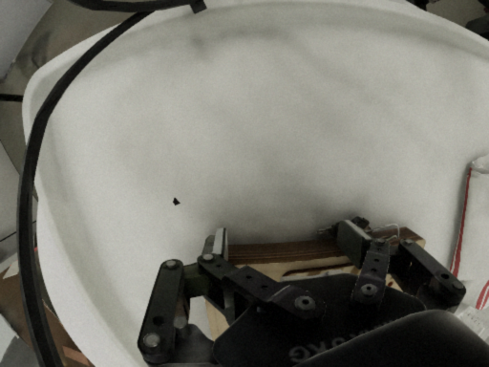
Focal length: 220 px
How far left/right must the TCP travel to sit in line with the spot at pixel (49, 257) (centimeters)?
It's 26.6 cm left.
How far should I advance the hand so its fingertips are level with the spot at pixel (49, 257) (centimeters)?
0.9 cm ahead.
